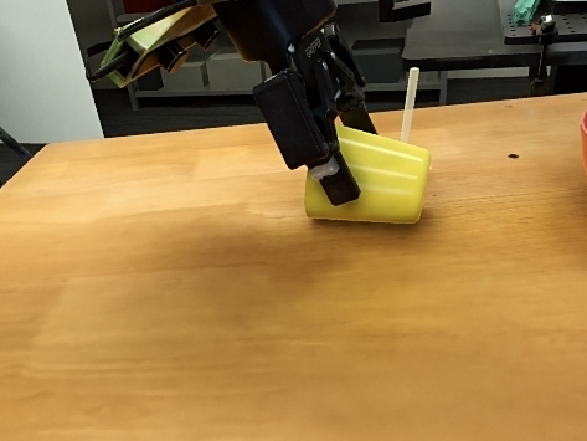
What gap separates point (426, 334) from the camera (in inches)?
12.26

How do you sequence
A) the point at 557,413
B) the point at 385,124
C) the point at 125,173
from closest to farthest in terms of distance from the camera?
the point at 557,413 → the point at 125,173 → the point at 385,124

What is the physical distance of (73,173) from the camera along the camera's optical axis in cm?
56.0

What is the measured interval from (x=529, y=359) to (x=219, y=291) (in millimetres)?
191

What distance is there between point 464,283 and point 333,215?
10.7 cm

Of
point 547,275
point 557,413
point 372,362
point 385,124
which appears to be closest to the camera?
point 557,413

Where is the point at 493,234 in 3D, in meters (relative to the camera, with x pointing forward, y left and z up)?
(0.394, -0.142, -0.009)

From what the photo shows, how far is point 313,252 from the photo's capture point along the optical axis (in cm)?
39.2

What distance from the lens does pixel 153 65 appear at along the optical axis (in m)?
0.37

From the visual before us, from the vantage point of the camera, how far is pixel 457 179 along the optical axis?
0.47 metres

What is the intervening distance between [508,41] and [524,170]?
414mm

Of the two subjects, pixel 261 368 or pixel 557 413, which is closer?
pixel 557 413

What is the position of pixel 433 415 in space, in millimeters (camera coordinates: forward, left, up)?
(264, -67, -94)

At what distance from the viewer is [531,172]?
18.52 inches

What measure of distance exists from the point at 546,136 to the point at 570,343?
29.2 cm

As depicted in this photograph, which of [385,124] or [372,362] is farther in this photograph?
[385,124]

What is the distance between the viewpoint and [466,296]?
0.34 m

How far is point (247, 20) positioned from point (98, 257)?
215 millimetres

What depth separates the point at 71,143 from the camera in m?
0.64

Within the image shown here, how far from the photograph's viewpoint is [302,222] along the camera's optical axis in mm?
430

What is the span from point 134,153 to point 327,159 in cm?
32.2

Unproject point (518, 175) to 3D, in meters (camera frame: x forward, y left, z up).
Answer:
(0.467, -0.190, 0.039)

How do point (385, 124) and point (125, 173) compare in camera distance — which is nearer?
point (125, 173)
